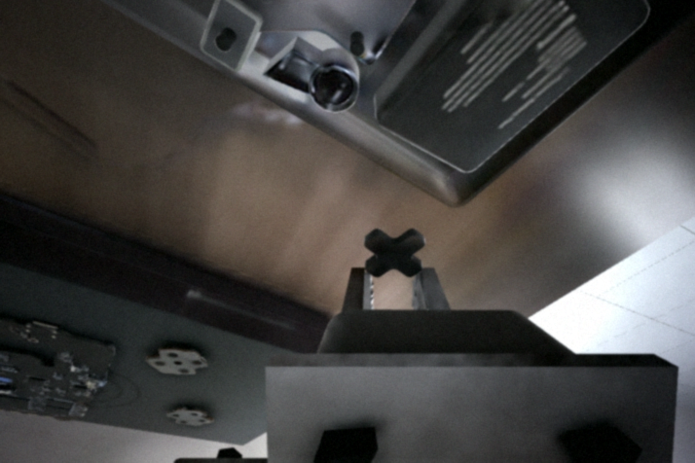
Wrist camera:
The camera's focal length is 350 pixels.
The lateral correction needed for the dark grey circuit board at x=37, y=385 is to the left.
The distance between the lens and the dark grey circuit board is 18 cm.
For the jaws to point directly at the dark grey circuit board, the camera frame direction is down.
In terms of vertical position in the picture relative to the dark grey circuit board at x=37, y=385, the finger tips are further up.
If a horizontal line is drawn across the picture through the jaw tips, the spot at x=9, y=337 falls below it.
